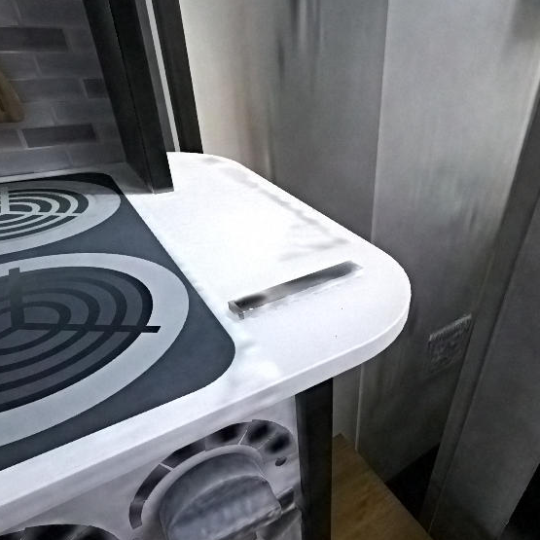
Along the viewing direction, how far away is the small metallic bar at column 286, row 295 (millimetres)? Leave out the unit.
166
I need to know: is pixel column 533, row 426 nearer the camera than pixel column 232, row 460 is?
nope
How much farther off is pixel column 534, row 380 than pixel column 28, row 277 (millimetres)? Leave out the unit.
212
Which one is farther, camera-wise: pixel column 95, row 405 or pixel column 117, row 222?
pixel column 117, row 222
